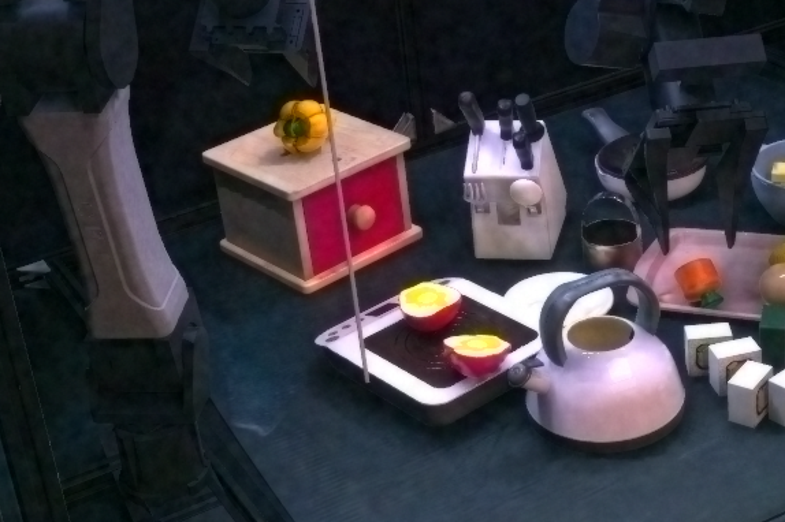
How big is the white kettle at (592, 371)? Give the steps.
Actual size: about 13.5 cm
Opposite edges: (566, 282), (616, 452)
Size in the image = sqrt((616 - 566)^2 + (452 - 282)^2) = 177 px
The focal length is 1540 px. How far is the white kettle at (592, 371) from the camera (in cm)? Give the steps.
Depth = focal length * actual size / size in the image = 1540 * 13.5 / 177 = 117.5 cm
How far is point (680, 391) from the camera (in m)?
1.21
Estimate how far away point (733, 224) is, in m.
1.33
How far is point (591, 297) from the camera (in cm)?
139.1
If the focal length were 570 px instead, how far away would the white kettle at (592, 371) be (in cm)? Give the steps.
Depth = focal length * actual size / size in the image = 570 * 13.5 / 177 = 43.5 cm
